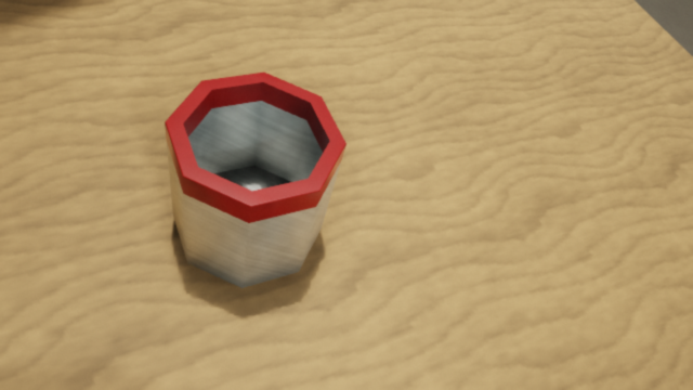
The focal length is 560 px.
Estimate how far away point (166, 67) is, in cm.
17.6
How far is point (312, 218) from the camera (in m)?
0.122
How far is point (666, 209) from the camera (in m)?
0.183
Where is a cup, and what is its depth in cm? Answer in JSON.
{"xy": [279, 181], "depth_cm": 15.2}
